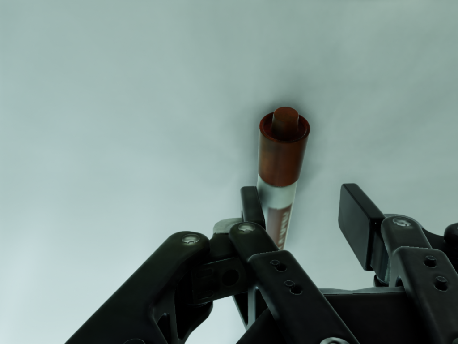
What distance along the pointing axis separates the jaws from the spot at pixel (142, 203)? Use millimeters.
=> Looks like 15 millimeters.
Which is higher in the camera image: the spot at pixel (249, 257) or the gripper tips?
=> The gripper tips are higher in the camera image.
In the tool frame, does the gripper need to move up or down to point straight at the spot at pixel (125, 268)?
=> It's down.
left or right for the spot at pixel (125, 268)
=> Left.
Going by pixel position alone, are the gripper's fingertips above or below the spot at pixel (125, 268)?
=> In the image, the gripper's fingertips are above the spot at pixel (125, 268).
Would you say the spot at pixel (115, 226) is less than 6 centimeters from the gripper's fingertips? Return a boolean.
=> false
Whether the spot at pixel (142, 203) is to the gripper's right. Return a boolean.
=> false
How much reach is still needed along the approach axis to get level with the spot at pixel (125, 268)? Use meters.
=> Close to 0.044 meters.
